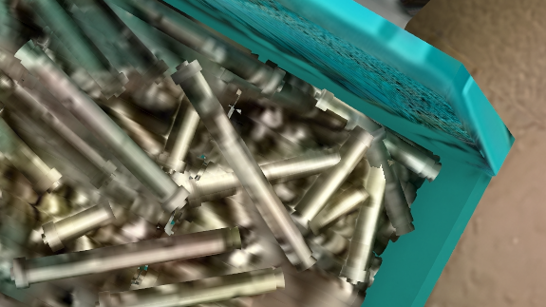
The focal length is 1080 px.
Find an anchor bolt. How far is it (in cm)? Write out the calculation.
Location: (54, 73)
Endpoints: (22, 46), (183, 207)
Size in the image = √((183 - 22)² + (207 - 46)²) = 228 px
True size ≈ 7.7 cm
Distance from the camera = focal length × true size / size in the image = 1080 × 7.7 / 228 = 36.5 cm
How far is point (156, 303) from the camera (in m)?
0.370
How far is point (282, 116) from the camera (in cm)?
38.6
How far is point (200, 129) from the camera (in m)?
0.383
